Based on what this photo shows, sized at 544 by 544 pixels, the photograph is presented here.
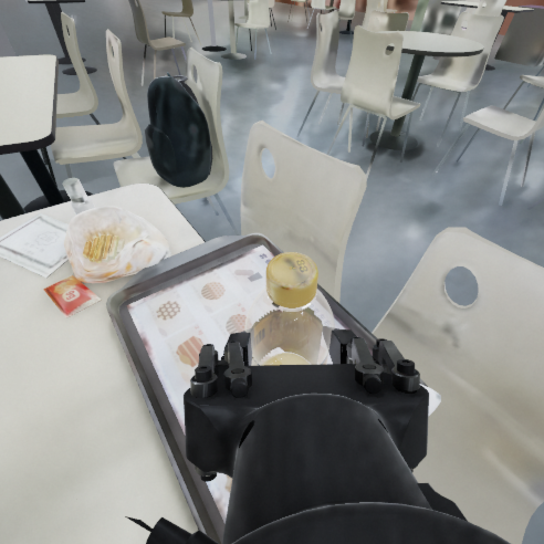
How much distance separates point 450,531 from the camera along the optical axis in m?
0.04

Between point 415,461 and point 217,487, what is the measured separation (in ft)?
0.94

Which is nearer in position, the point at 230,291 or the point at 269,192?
the point at 230,291

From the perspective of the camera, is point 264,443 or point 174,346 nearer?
point 264,443

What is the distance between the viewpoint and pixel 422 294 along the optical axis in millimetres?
508

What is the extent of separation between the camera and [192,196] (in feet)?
4.19

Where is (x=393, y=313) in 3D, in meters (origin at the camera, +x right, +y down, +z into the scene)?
(0.222, 0.075, 0.560)

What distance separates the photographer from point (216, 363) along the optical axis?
15.9 cm

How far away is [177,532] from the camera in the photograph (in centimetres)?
6.7

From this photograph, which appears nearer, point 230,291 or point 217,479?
point 217,479

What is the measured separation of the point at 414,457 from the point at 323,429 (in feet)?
0.19

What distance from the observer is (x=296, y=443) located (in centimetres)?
7.0

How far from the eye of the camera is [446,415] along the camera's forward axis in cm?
62.9

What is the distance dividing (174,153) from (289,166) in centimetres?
69.7

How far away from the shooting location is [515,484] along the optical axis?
0.57 meters

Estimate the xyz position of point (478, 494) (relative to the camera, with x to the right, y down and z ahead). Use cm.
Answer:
(39.5, 42.6, 58.9)

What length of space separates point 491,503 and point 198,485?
0.59 m
